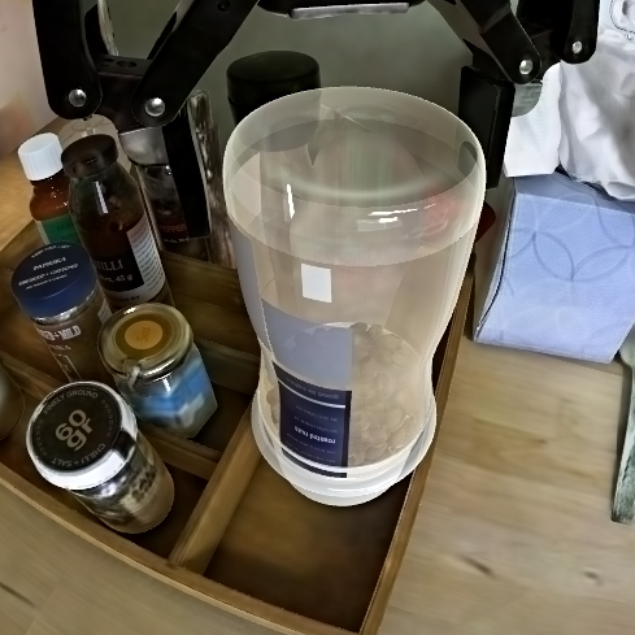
* **measured depth of the spot at pixel 403,33:** 33.6 cm
* **estimated depth of the tall clear plastic jar at 336,360:** 15.4 cm
* **deeper object, the spot at pixel 129,98 vs the spot at pixel 323,555:** The spot at pixel 323,555
* **camera distance the spot at pixel 251,340 minus the spot at pixel 509,26:** 23.9 cm
